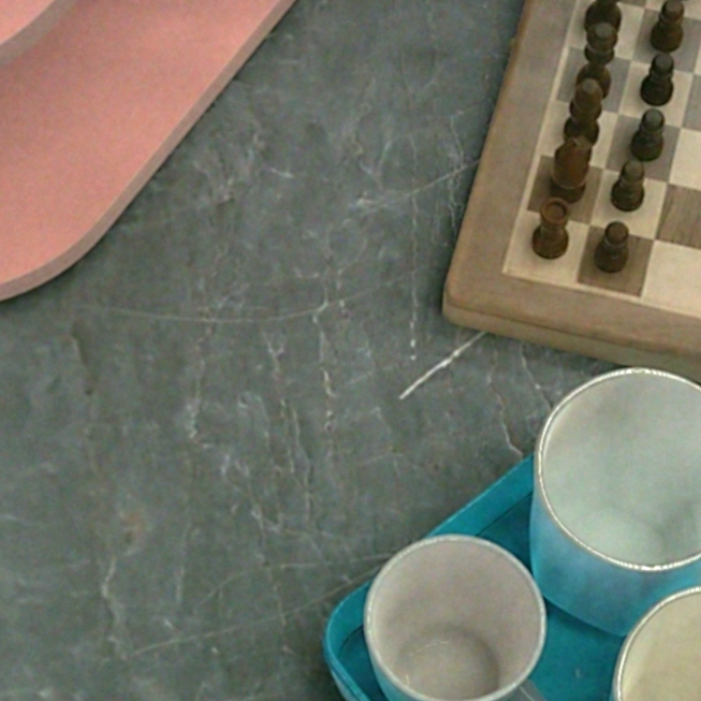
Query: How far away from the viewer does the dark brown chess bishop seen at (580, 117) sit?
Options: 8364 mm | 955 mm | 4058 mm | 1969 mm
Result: 955 mm
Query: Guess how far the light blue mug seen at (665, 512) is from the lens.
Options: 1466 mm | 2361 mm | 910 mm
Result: 910 mm
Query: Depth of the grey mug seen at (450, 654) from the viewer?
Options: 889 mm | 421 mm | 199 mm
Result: 889 mm
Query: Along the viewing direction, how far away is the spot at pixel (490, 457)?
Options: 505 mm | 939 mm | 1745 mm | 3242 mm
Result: 939 mm
